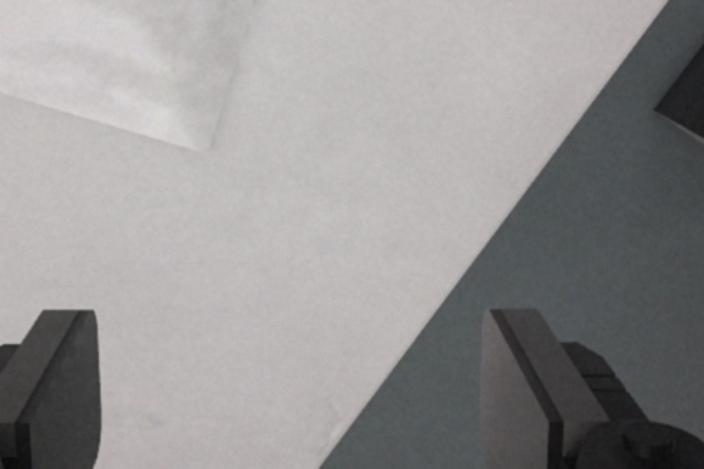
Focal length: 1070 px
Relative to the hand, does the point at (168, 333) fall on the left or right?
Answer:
left
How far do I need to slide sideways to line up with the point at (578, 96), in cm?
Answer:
right by 8.1 centimeters
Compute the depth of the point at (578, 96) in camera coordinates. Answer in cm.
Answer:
30.1 centimeters
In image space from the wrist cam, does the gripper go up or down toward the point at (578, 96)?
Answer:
up
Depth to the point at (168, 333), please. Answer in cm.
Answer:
31.8 centimeters
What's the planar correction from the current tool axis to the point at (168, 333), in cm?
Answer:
left by 3.6 centimeters, down by 5.8 centimeters
